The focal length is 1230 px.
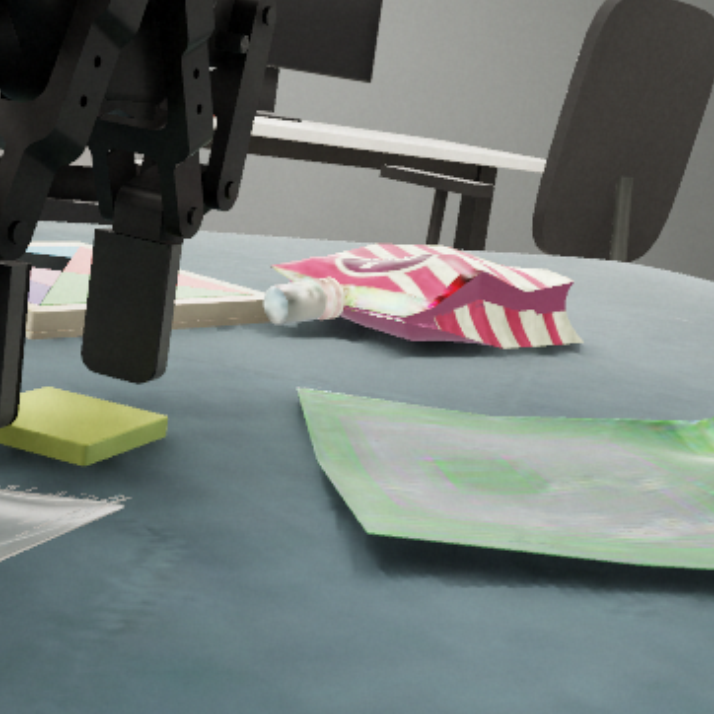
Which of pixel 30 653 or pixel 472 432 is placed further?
pixel 472 432

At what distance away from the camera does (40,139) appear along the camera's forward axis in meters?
0.253

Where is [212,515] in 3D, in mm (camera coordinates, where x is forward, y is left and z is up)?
(257, 30, -33)

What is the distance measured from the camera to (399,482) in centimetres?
29.3

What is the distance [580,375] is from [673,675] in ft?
0.856

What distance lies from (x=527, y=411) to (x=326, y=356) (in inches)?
3.09

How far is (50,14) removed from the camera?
0.253 m

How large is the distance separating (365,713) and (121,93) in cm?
15.9

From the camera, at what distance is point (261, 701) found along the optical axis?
0.598 ft

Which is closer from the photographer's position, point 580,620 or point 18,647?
point 18,647

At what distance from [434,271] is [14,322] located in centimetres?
23.9

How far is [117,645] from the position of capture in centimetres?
19.4

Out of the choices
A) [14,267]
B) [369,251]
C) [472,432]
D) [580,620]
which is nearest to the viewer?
[580,620]

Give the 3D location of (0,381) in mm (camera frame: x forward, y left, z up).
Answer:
(266, 75, -5)

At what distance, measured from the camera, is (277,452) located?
30.8cm

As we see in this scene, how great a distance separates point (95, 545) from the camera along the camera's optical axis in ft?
0.763

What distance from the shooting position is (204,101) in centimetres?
30.4
